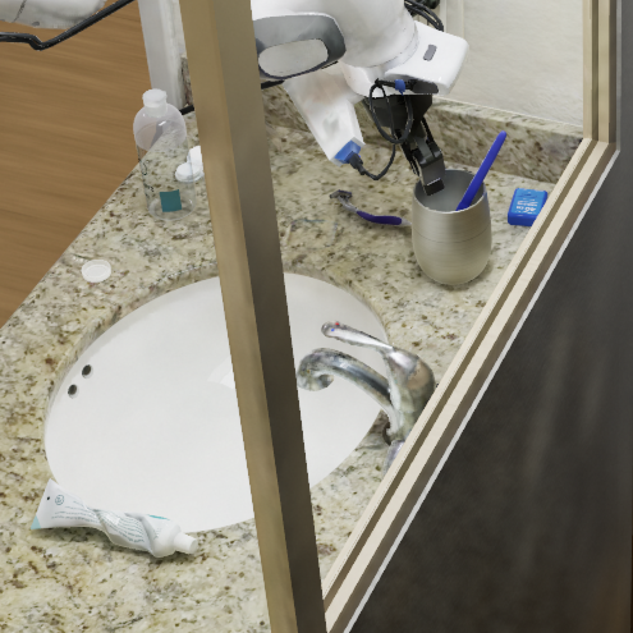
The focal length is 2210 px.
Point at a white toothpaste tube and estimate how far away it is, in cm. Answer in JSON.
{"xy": [60, 505], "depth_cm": 215.2}
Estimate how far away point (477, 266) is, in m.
2.411
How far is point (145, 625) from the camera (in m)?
2.069
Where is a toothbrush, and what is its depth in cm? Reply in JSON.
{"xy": [462, 206], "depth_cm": 240.0}
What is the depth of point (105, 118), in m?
4.111
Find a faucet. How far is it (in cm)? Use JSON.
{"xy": [409, 397], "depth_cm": 218.8}
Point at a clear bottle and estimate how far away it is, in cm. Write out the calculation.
Pixel: (166, 143)
Opposite edges: (139, 167), (190, 158)
Size in pixels = √((190 - 139)² + (167 - 158)²) = 52 px
True size ≈ 5.8 cm
Distance = focal length · true size / size in pixels = 2210 · 5.8 / 52 = 246.5 cm
